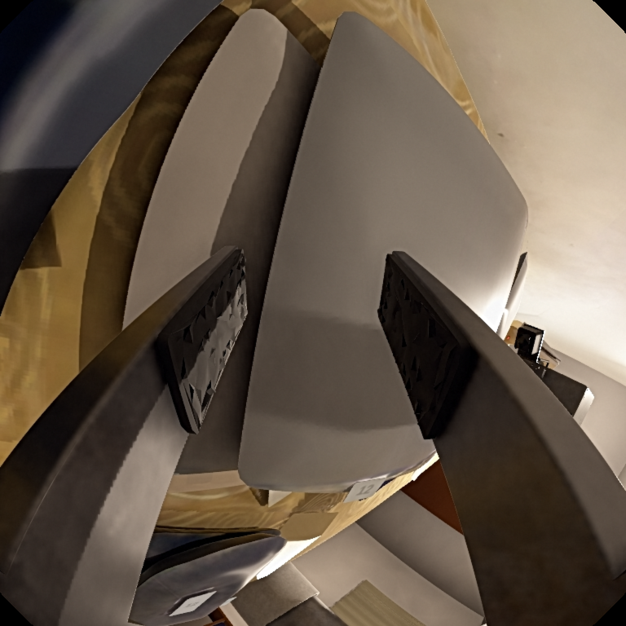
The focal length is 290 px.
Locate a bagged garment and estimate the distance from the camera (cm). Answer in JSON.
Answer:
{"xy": [182, 575], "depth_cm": 13.5}

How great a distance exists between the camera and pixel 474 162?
0.452 feet

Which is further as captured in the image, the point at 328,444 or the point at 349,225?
the point at 328,444

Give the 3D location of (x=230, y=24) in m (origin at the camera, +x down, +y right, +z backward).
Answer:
(-0.127, -0.036, -0.078)

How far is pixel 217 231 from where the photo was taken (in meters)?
0.10

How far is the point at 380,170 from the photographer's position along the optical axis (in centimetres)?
11.3

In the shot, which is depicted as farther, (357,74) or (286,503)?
(286,503)

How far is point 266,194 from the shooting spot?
0.11 metres

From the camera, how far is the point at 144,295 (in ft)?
0.32

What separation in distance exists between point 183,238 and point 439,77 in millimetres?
250

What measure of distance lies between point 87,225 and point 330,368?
12.1 cm

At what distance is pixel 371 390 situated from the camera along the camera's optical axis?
5.90 inches

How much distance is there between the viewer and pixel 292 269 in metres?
0.11

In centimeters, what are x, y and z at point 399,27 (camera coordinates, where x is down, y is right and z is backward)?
(-20.7, 6.3, -12.9)

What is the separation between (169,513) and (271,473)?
0.351 feet

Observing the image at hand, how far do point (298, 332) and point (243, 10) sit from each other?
155 mm

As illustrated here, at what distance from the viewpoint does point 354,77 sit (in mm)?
96

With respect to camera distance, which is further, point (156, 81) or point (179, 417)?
point (156, 81)
